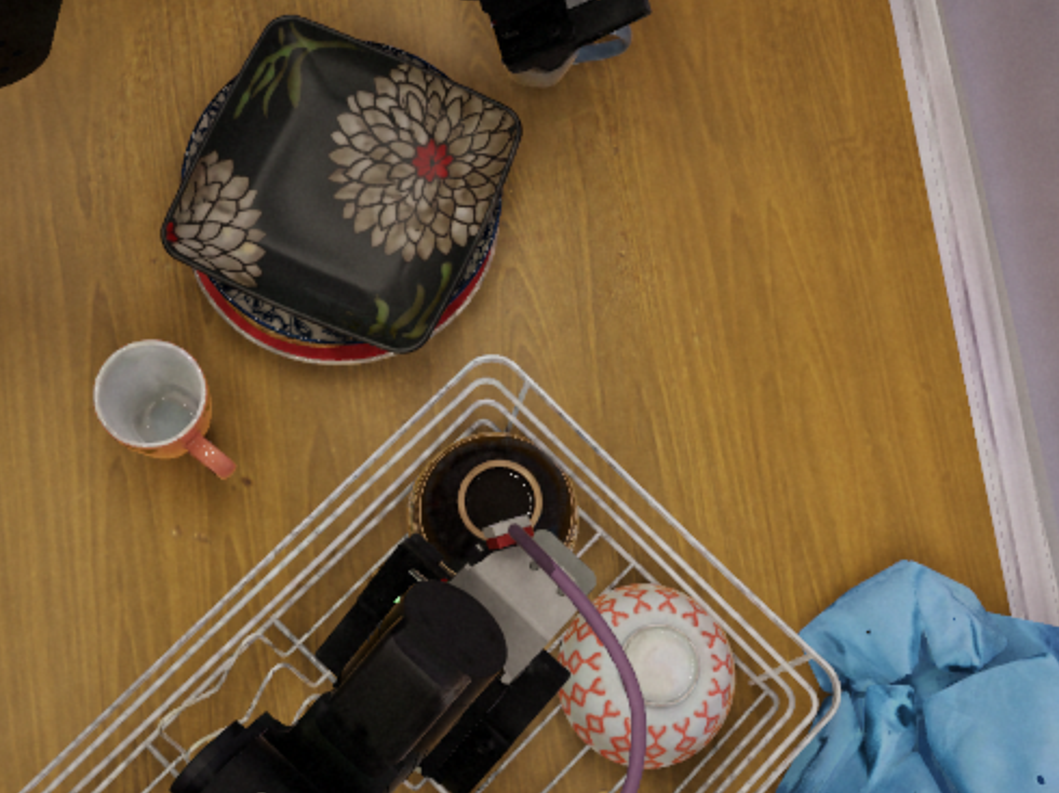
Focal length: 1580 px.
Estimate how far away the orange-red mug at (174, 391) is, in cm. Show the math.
Physical span ≈ 6.9 cm
Edges: (154, 457), (187, 352)
Span in pixels = sqrt((187 - 154)^2 + (457 - 352)^2) = 110 px
Distance from the camera = focal length * physical span / span in pixels = 1580 * 6.9 / 110 = 99.1 cm
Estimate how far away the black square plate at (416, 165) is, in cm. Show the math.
Physical span ≈ 19.6 cm
Edges: (211, 123), (477, 246)
Span in pixels = sqrt((477 - 211)^2 + (246 - 123)^2) = 293 px
Distance from the camera = focal length * physical span / span in pixels = 1580 * 19.6 / 293 = 105.7 cm
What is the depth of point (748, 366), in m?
1.113
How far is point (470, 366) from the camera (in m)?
0.973
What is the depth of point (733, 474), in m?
1.092
